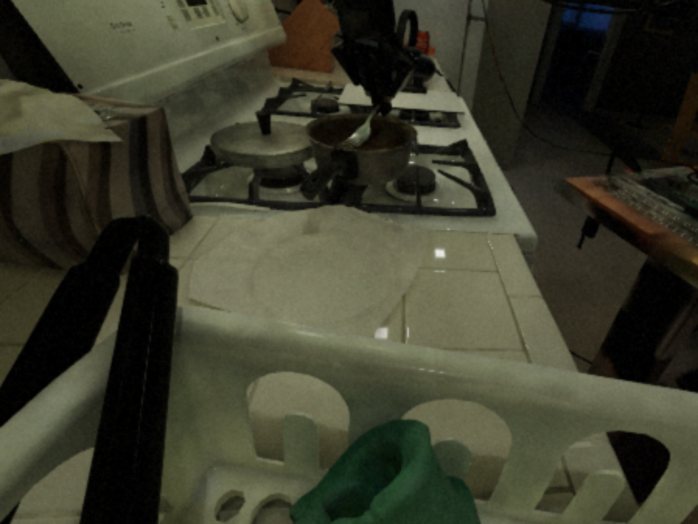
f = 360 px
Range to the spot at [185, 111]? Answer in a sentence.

The depth is 0.706 m.

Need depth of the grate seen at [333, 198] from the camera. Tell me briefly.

Around 0.533 m.

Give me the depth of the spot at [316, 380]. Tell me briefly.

Maybe 0.306 m.

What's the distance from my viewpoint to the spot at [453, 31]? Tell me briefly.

1.515 m.

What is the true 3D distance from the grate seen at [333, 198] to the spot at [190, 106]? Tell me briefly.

Roughly 0.362 m.

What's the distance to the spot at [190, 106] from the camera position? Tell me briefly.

Maybe 0.719 m.

